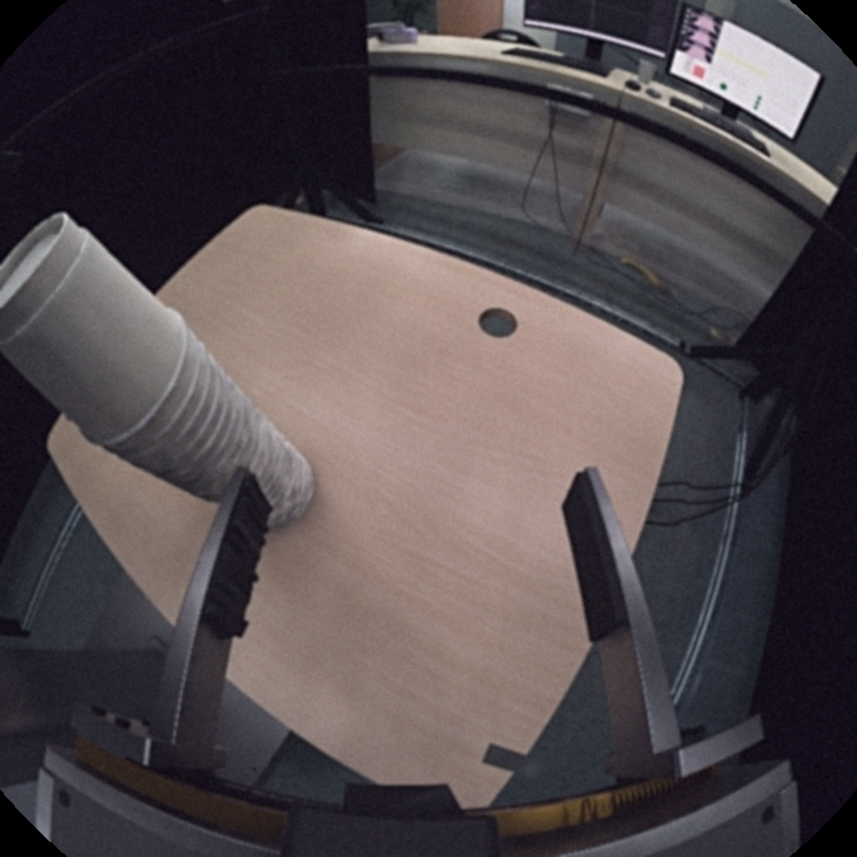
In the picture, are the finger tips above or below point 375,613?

above

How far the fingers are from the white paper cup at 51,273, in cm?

15.9

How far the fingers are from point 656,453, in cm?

37.5

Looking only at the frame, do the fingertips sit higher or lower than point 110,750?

higher

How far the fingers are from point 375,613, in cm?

26.6

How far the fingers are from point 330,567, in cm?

27.4

